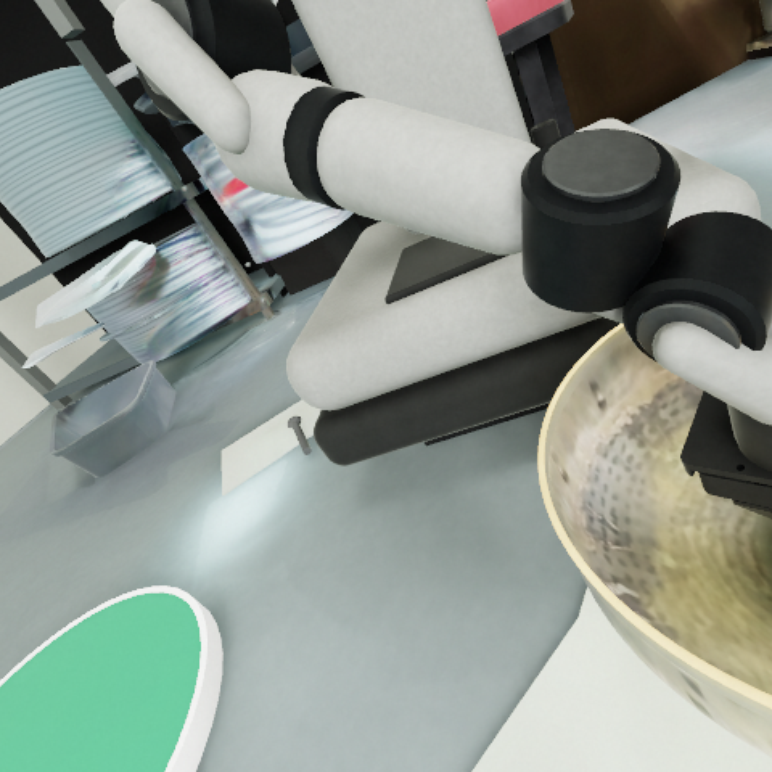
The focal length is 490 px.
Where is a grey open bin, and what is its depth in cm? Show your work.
Location: (137, 417)
Edges: (62, 456), (170, 384)
Apparent span = √((170 - 62)² + (456 - 384)²) = 130 px
Actual span ≈ 29.7 cm
Depth = focal length × actual span / apparent span = 490 × 29.7 / 130 = 111.9 cm
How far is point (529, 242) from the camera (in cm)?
21.8
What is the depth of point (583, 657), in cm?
34.8
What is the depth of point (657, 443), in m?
0.408
